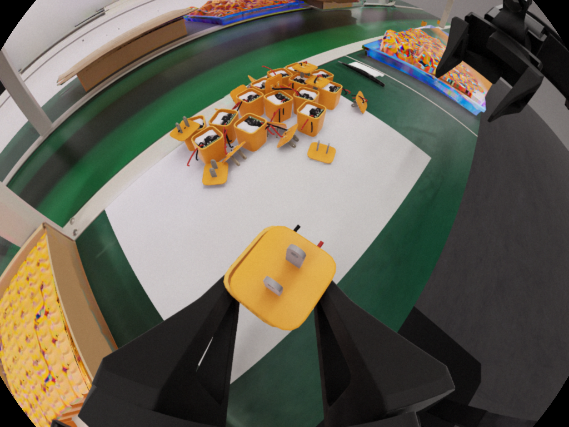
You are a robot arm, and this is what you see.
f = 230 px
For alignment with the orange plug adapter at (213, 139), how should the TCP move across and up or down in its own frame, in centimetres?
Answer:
7.8 centimeters left and 3.8 centimeters up
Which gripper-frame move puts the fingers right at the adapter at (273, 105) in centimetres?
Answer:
0.9 centimeters left, 7.2 centimeters up and 23.1 centimeters forward
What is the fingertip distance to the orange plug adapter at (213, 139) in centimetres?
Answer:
approx. 19.9 centimeters
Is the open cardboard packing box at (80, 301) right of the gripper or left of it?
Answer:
left
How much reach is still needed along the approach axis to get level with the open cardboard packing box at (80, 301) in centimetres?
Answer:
approx. 1.4 centimeters
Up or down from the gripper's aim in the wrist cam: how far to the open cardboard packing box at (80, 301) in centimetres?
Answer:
7.5 centimeters down
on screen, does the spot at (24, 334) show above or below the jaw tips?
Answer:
below
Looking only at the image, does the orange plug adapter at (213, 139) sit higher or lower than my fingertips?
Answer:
higher
